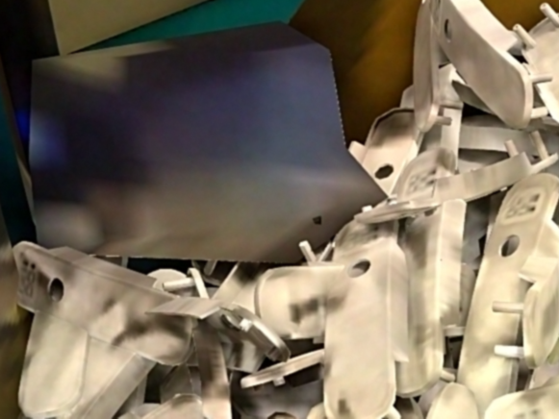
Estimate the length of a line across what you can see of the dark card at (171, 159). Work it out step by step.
Physical span: about 12.3 cm
Edges: (31, 182), (343, 132)
Span in the image = sqrt((343 - 31)^2 + (182 - 132)^2) = 316 px
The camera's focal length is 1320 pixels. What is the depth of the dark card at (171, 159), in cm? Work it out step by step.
Distance from the camera = focal length * physical span / span in the image = 1320 * 12.3 / 316 = 51.4 cm
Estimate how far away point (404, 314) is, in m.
0.430
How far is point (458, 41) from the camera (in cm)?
48.7
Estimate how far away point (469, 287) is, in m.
0.478
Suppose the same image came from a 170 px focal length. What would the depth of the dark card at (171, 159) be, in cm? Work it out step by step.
Distance from the camera = focal length * physical span / span in the image = 170 * 12.3 / 316 = 6.6 cm
